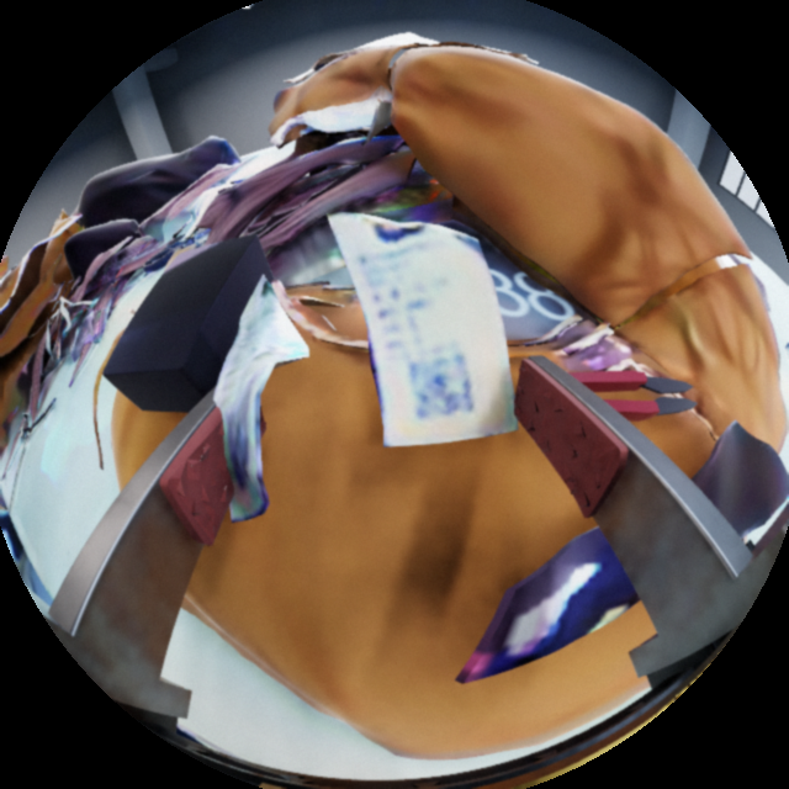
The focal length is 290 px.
fingertips to the red-handled snips at (x=657, y=385) = 12.0 centimeters
